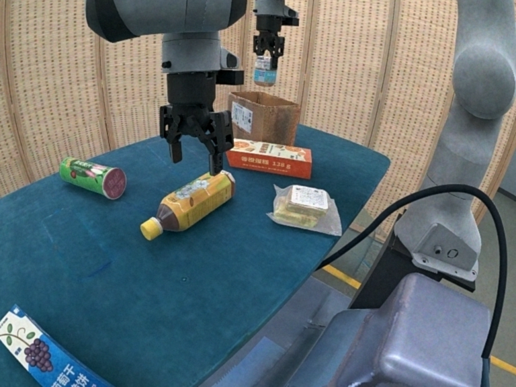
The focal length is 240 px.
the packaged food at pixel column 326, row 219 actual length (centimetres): 13.2
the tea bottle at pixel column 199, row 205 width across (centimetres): 6.6
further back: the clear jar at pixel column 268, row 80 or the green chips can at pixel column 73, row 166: clear jar
